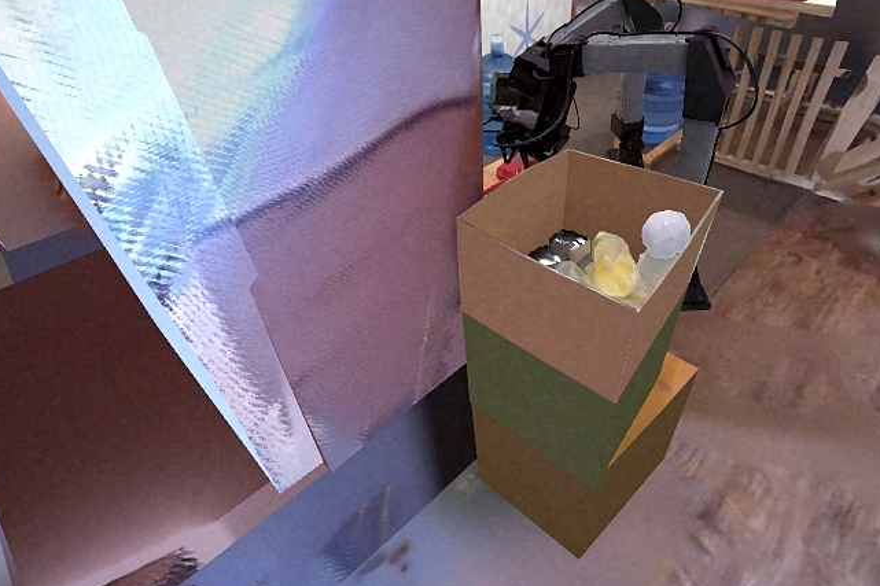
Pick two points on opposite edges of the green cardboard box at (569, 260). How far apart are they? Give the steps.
True size ≈ 48.4 cm
Edges: (511, 430), (605, 159)
Size in pixels = √((605 - 511)² + (430 - 159)²) = 287 px
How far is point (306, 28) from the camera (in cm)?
45.4
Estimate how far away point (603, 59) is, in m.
0.875
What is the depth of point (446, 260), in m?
0.744
